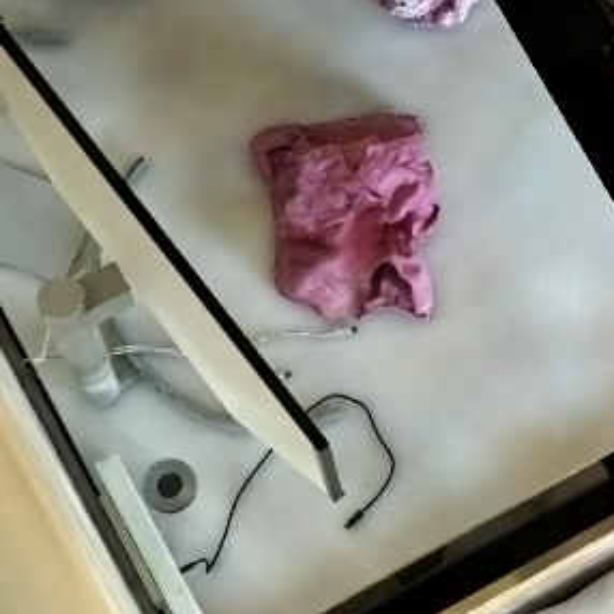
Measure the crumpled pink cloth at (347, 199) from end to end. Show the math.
Actual span: about 25.1 cm
Opposite edges: (339, 120), (360, 319)
Span in pixels = sqrt((360 - 339)^2 + (319 - 120)^2) = 200 px
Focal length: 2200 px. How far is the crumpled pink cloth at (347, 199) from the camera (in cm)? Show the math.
Depth = focal length * actual span / span in pixels = 2200 * 25.1 / 200 = 276.1 cm
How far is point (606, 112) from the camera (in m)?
3.687
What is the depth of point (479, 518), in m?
2.675
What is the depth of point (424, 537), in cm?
266.3
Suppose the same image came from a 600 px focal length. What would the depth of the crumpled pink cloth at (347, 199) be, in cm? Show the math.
Depth = focal length * actual span / span in pixels = 600 * 25.1 / 200 = 75.3 cm
